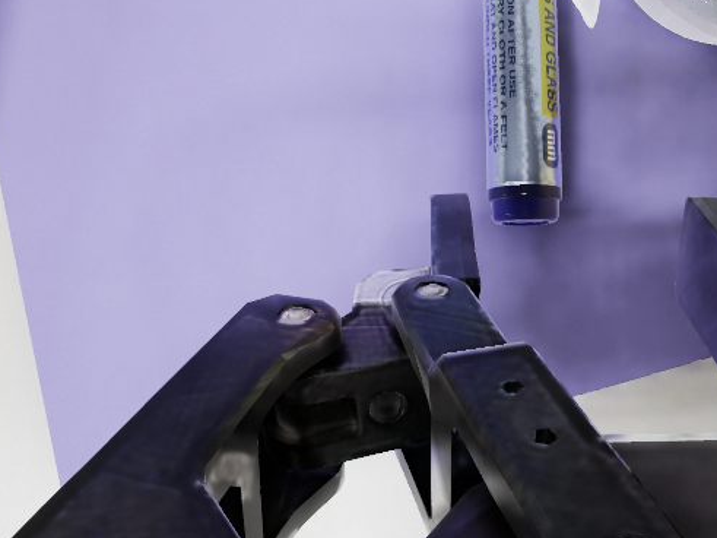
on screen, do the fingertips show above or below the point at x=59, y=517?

The fingertips appear above the point at x=59, y=517 in the image.

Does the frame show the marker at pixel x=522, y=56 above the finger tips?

Yes.

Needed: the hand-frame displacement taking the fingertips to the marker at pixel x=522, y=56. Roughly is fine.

1 centimeter left, 2 centimeters up and 5 centimeters forward to get there.

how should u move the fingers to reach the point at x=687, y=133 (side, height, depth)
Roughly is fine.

To get to the point at x=687, y=133: 4 centimeters right, 0 centimeters up and 5 centimeters forward.

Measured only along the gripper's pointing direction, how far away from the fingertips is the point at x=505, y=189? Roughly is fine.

Looks like 3 centimeters.

